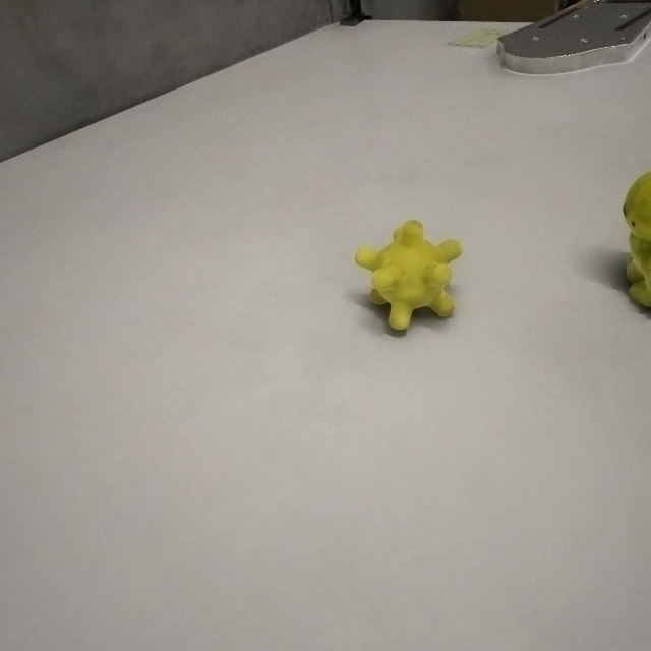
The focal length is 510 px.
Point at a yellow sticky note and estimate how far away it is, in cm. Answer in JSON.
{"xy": [487, 37], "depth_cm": 81.4}
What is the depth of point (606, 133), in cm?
50.2
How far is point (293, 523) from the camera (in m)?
0.263
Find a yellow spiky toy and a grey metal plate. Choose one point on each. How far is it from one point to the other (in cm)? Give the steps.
Yellow spiky toy: at (412, 287), depth ≈ 33.0 cm
Grey metal plate: at (565, 32), depth ≈ 69.6 cm
Difference across the image ≈ 46.7 cm
Depth difference = 69.6 − 33.0 = 36.6 cm
Total distance = √(difference across the image² + depth difference²) = √(46.7² + 36.6²) = 59.3 cm
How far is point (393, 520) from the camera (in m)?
0.253
